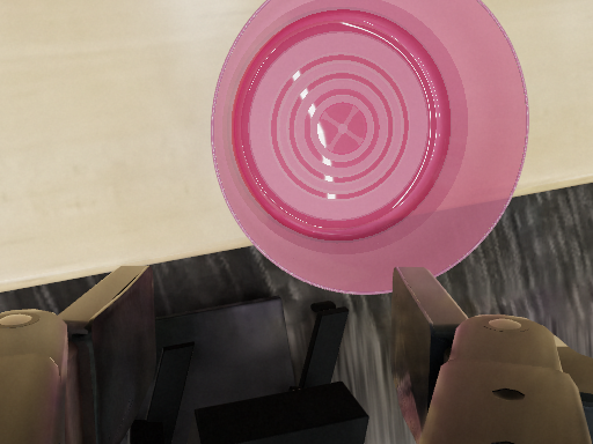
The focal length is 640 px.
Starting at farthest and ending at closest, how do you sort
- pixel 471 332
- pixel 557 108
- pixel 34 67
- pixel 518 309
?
pixel 518 309 → pixel 557 108 → pixel 34 67 → pixel 471 332

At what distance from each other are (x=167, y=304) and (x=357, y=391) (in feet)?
1.482

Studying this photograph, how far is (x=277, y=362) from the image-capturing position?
1.236 m

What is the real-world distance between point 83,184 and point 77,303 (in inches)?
6.62

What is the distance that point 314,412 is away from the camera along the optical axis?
89.6cm

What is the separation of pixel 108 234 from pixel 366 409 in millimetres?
1225

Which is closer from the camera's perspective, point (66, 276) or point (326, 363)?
point (66, 276)

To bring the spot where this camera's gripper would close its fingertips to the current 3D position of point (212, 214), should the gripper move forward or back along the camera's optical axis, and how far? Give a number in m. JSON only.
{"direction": "forward", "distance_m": 0.139}

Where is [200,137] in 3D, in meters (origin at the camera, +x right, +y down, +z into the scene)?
(-0.039, -0.034, 0.260)

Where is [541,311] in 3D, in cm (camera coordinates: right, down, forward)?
(55.7, 20.4, 146.1)

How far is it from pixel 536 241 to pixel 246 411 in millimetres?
824

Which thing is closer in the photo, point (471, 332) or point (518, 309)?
point (471, 332)

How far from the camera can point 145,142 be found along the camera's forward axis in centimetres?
25.6

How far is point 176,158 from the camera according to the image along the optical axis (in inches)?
10.22

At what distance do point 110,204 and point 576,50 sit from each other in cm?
21.6

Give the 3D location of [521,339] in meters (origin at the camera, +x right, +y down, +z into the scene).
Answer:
(0.026, 0.014, 0.074)

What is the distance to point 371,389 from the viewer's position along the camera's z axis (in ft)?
4.550

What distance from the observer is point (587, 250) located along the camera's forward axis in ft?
4.803

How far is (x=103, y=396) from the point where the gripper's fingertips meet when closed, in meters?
0.043

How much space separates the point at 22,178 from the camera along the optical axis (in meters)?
0.248

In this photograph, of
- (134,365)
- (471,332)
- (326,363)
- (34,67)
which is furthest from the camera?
(326,363)

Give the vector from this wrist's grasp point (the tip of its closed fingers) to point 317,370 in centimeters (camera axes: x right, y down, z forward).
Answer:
(4.6, 26.9, 111.3)

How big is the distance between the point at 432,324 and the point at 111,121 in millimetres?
195

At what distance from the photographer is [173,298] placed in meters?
1.249

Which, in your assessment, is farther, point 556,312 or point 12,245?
point 556,312

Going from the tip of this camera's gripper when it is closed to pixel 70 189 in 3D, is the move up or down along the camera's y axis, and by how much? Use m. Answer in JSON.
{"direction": "up", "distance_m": 0.031}

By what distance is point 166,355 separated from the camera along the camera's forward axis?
1162 mm
